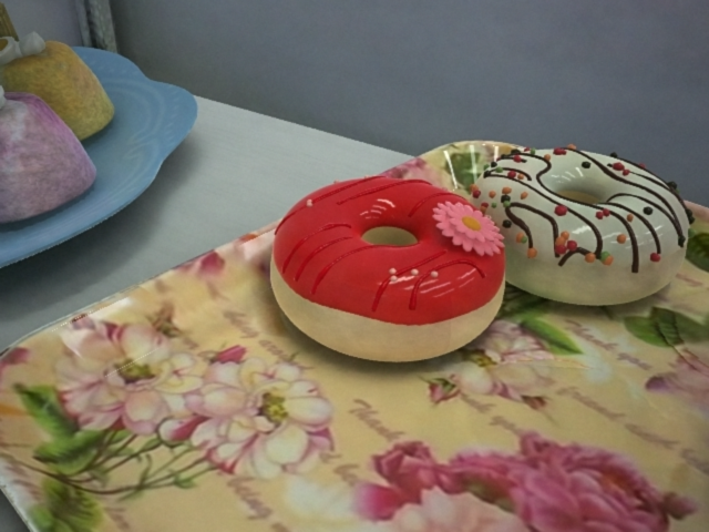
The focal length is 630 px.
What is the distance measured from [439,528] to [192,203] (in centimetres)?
16.3

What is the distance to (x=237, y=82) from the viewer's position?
45.1 cm

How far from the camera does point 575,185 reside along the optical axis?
0.209 m

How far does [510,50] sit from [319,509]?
0.275 m

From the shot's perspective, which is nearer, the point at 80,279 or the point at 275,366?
the point at 275,366

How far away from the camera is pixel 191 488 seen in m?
0.134

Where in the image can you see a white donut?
[617,231]

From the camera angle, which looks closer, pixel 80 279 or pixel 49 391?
pixel 49 391

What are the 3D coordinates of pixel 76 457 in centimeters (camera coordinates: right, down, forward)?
(-6.1, 4.2, 14.0)

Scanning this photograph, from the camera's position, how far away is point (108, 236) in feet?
0.738

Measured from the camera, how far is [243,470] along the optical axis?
13.9 centimetres

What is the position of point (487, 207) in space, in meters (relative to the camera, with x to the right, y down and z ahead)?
(0.041, -0.018, 0.194)

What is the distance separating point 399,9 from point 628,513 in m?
0.300

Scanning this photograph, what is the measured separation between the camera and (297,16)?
39.8cm

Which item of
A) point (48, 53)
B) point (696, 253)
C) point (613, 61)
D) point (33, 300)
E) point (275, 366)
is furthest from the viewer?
point (613, 61)

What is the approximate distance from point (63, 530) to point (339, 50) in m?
0.335

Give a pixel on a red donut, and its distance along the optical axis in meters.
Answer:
(368, 252), 0.161 meters

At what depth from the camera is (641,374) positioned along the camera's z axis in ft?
0.551

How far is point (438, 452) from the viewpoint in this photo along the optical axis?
144 mm
